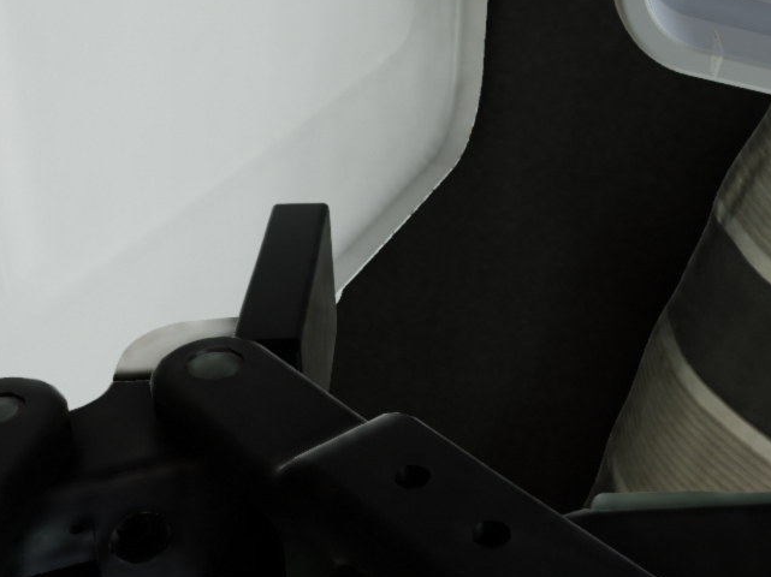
[request] From the wrist camera view, is the spot at 160,107 on the gripper's left side? Answer in JSON.
[reply] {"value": true}
[request] Where is the spot at 733,351 left-right relative to the gripper fingers, and how far? (in mm) Answer in JSON. Positive means right.
[reply] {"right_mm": 122}
[request] Tell me the along-axis distance from the gripper's tips to the spot at 160,107. (in mm) Answer in JSON.
[reply] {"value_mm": 197}
